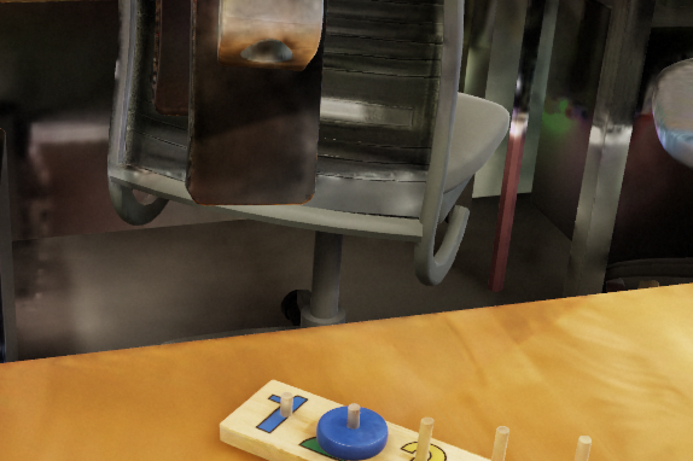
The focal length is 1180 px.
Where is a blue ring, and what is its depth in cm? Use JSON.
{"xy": [362, 443], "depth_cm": 61.1}
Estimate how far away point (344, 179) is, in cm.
157.4
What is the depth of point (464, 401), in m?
0.694
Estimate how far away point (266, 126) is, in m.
0.199
